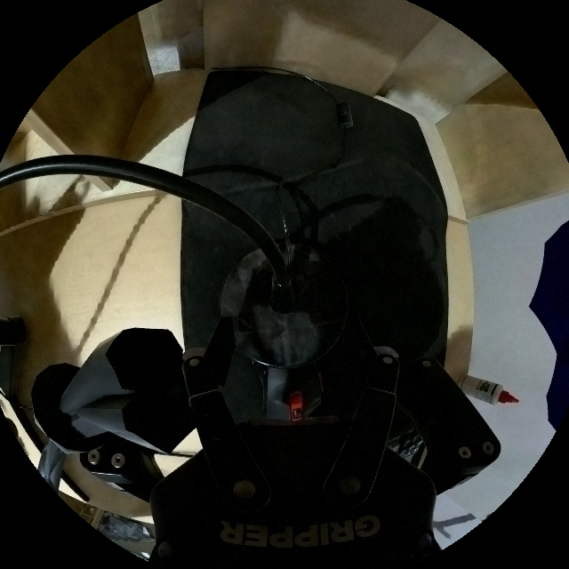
**To get the tool pointing straight at the white glue bottle at (490, 391), which way do I go and by how much? Round it.**
right: 15 inches, down: 8 inches

**To get the tool pointing straight at the inline cord switch, which way do I go and by how much? Round it.**
right: 3 inches, up: 8 inches

**To get the tool pointing straight at the point at (258, 151), which way do I go and by how much? Round it.**
left: 1 inch, up: 5 inches

